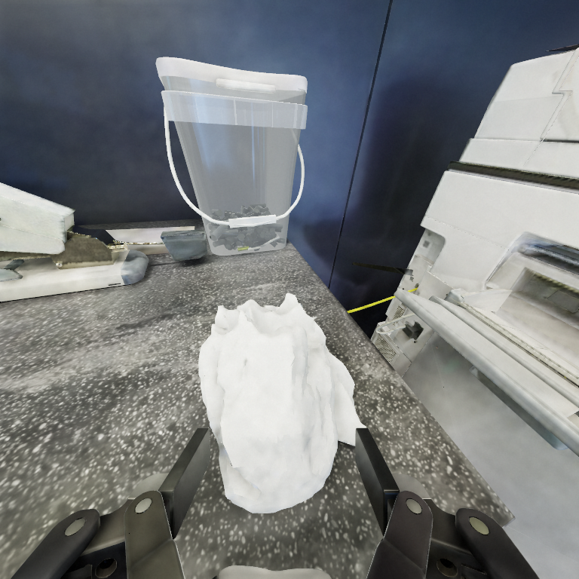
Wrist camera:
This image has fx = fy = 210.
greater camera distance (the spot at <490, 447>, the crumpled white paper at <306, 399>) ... spot at <490, 447>
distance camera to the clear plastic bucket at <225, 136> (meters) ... 0.269
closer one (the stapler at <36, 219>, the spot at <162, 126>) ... stapler at <36, 219>
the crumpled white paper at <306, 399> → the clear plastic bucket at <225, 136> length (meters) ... 0.318
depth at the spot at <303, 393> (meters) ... 0.124
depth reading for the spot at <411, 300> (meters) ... 0.207
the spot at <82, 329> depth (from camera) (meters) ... 0.237
